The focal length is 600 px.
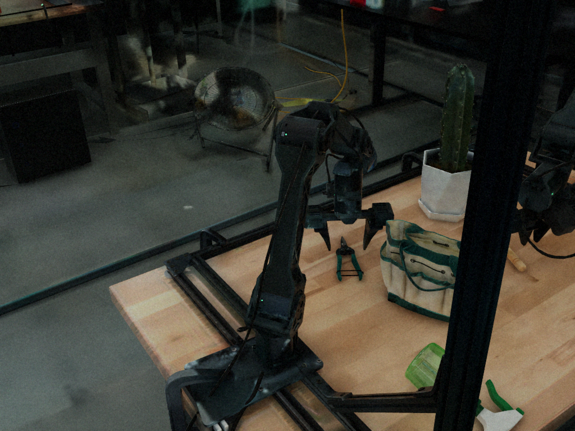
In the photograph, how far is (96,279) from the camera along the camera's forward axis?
8.839 ft

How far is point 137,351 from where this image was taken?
7.552ft

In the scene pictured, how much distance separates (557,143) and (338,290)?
0.501m

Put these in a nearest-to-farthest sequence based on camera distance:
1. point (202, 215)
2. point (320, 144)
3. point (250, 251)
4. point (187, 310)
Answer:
point (320, 144)
point (187, 310)
point (250, 251)
point (202, 215)

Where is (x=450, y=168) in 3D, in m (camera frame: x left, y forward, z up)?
(-0.382, 1.411, 0.110)

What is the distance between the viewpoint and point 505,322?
1140 millimetres

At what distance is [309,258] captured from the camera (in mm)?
1331

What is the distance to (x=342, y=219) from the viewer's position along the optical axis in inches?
48.84

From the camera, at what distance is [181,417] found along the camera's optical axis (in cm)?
103.1

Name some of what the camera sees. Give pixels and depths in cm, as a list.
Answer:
- green cactus (456, 154): 137.4 cm
- green spray bottle (512, 417): 93.5 cm
- pruning shears (344, 244): 135.7 cm

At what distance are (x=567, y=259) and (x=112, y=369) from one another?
1.625 meters

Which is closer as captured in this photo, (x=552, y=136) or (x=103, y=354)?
(x=552, y=136)

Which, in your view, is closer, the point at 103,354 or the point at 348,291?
the point at 348,291

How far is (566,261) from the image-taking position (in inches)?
51.05

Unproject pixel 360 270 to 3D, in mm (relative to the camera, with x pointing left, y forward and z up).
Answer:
(-154, 1269, -115)

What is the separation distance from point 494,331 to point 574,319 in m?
0.162

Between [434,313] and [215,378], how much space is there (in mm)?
434

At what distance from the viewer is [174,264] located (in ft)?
4.234
